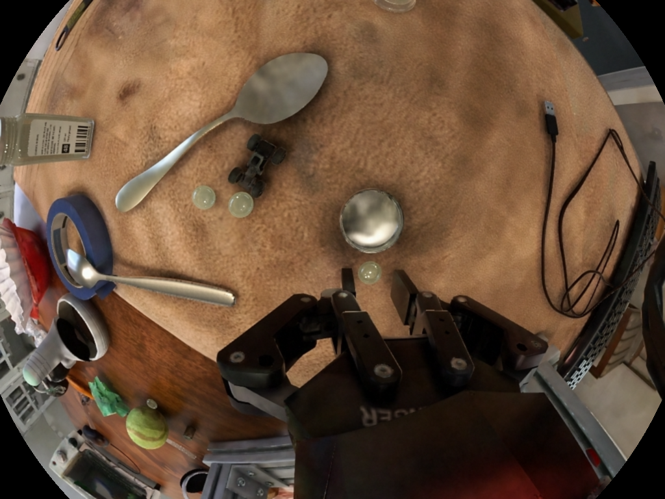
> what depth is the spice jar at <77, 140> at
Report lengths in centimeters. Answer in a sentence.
The spice jar at <77, 140> appears at a camera distance of 12.2 cm.
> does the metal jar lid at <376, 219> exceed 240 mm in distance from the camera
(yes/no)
No
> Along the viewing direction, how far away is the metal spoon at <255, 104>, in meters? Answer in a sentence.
Relative to the camera, the metal spoon at <255, 104> sits at a depth of 0.143 m.
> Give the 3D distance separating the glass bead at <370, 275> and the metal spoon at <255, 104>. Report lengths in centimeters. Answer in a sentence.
The 3D distance between the glass bead at <370, 275> and the metal spoon at <255, 104> comes to 14.2 cm.
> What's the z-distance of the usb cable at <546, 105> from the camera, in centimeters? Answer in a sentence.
In this image, the depth of the usb cable at <546, 105> is roughly 13.4 cm.
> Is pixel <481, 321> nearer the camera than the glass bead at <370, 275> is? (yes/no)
Yes
